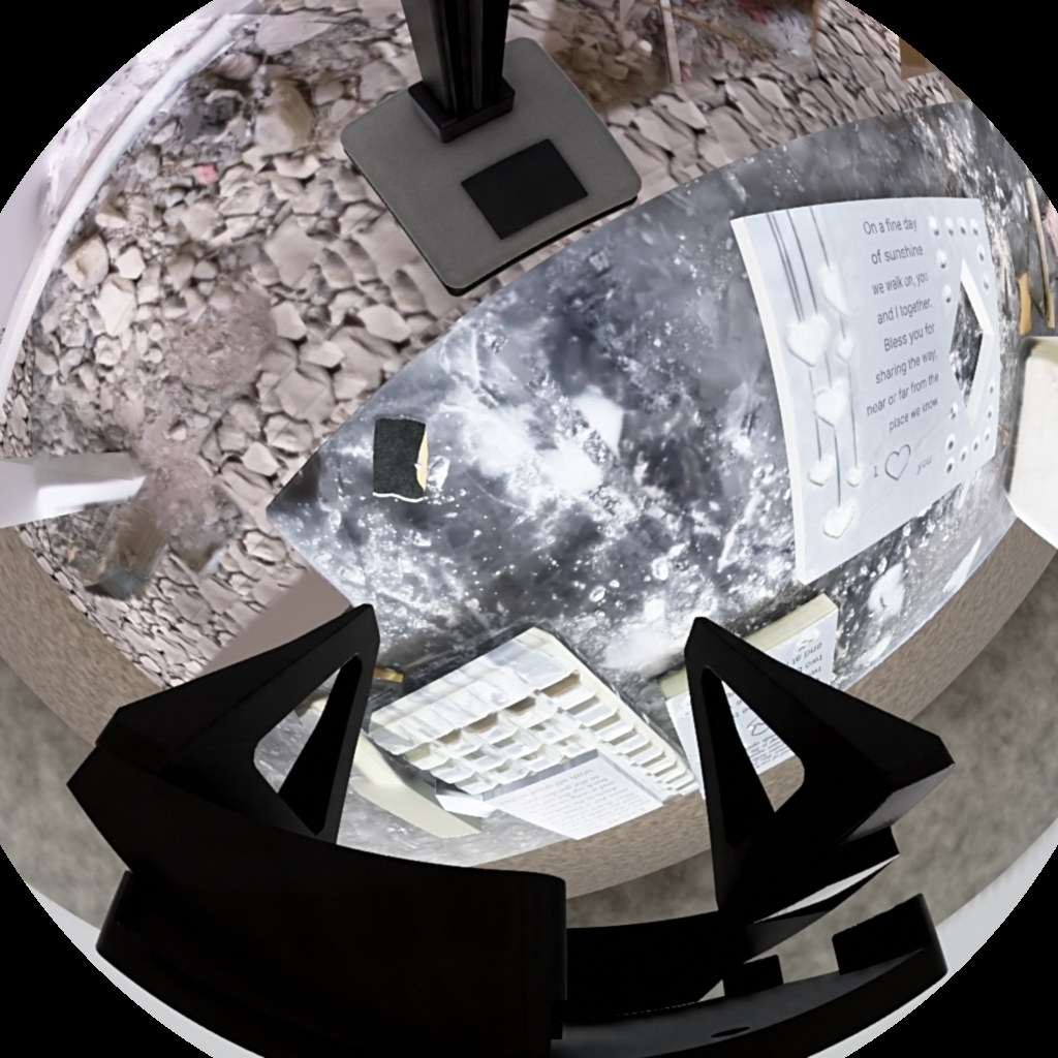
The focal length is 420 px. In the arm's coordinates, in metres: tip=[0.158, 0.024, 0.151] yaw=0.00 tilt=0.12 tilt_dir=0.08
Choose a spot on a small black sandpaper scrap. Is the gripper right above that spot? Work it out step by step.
Small black sandpaper scrap: at (387, 480)
Spot straight below the gripper: (509, 477)
Gap right in the image ≈ -0.063 m
Gap up in the image ≈ 0.000 m
Image right, in the arm's axes = (cos(yaw), sin(yaw)) = (cos(0.00), sin(0.00)) = (1.000, 0.000)
Image up, in the arm's axes = (-sin(yaw), cos(yaw)) = (0.000, 1.000)
Move = gap right * image right + gap up * image up = -0.063 * (1.000, 0.000) + 0.000 * (0.000, 1.000) = (-0.063, 0.000) m
New position = tip + move = (0.158, 0.024) + (-0.063, 0.000) = (0.095, 0.024) m
Length of the move = sqrt((-0.063)^2 + 0.000^2) = 0.063 m
Lined up (within 0.02 m)? 0.063 >= 0.02, so no
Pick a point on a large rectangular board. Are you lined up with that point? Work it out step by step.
Large rectangular board: at (885, 349)
Spot straight below the gripper: (509, 477)
Gap right in the image ≈ 0.229 m
Gap up in the image ≈ 0.100 m
Image right, in the arm's axes = (cos(yaw), sin(yaw)) = (cos(0.00), sin(0.00)) = (1.000, 0.000)
Image up, in the arm's axes = (-sin(yaw), cos(yaw)) = (0.000, 1.000)
Move = gap right * image right + gap up * image up = 0.229 * (1.000, 0.000) + 0.100 * (0.000, 1.000) = (0.229, 0.100) m
New position = tip + move = (0.158, 0.024) + (0.229, 0.100) = (0.387, 0.124) m
Length of the move = sqrt(0.229^2 + 0.100^2) = 0.250 m
Lined up (within 0.02 m)? 0.250 >= 0.02, so no
